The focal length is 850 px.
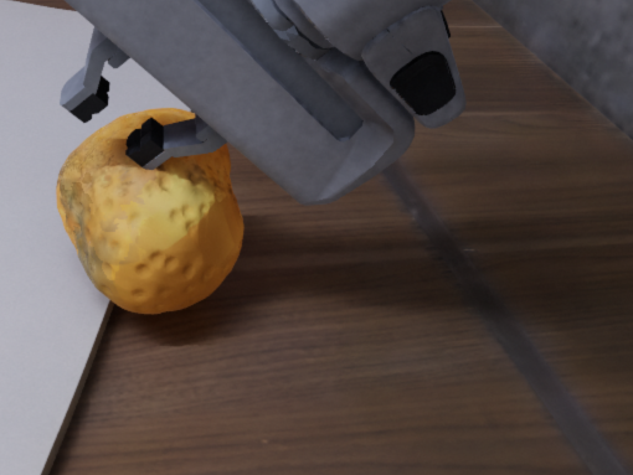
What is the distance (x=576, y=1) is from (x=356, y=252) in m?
0.393

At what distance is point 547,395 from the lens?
0.479m

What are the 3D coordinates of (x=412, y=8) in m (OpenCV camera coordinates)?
(0.036, -0.087, 0.332)

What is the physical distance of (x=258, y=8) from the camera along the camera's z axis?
0.336 meters

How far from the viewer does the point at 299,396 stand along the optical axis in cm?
44.3

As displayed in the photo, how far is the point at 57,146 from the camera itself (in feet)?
1.861

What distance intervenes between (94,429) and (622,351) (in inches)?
12.15

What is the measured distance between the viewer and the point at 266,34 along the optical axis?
0.359m

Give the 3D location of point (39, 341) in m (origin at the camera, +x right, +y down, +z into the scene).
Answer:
(-0.142, 0.053, 0.422)

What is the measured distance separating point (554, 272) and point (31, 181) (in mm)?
342

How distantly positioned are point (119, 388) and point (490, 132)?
40.8 cm

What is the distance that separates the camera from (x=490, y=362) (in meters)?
0.491

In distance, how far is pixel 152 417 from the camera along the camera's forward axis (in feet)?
1.356

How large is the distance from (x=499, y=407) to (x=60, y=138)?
1.102 feet

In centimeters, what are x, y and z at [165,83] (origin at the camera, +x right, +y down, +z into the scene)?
(-6.6, -6.7, 36.8)

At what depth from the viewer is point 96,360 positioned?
0.436 metres

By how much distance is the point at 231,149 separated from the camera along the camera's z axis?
2.053ft
